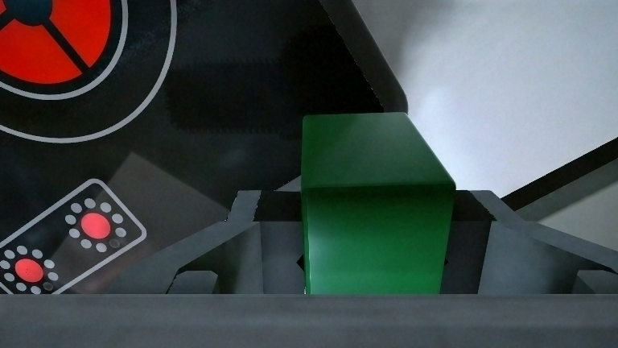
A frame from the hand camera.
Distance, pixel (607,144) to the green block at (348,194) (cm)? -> My estimate is 83.4 centimeters.
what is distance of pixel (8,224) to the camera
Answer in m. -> Maybe 0.147 meters.
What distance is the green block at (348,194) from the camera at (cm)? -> 6.4 centimeters.
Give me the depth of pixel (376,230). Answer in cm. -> That's 6.7 centimeters.
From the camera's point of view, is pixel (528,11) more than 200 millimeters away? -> no
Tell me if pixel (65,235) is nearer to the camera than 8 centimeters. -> no
